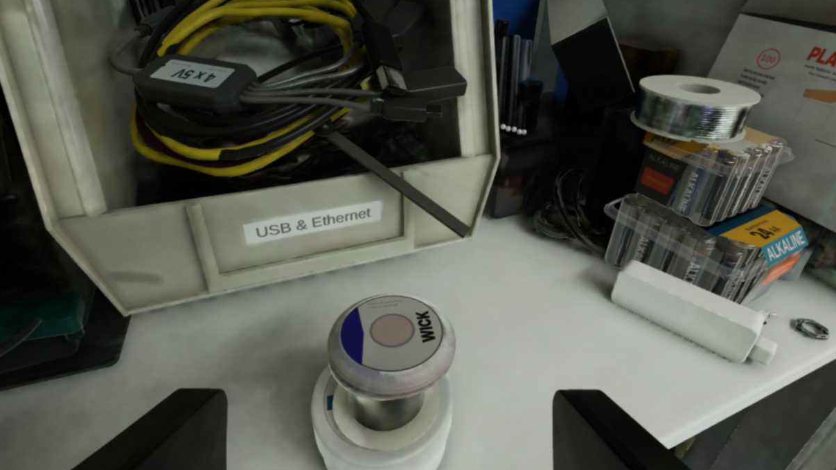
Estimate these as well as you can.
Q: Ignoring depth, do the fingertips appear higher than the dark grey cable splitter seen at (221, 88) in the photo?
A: No.
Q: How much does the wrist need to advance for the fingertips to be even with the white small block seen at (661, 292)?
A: Estimated 0.164 metres.
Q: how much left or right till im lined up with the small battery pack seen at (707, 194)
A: It's 0.166 metres to the right.
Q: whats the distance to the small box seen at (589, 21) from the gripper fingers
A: Estimated at 0.299 metres.
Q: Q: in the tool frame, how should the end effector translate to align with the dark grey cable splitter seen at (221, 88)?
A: Roughly 0.079 metres to the left and 0.095 metres up.
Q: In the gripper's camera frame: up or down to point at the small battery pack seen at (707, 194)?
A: The gripper should go up.
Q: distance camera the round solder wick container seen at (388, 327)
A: I'd say 0.152 metres.
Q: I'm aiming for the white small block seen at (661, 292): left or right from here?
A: That's right.
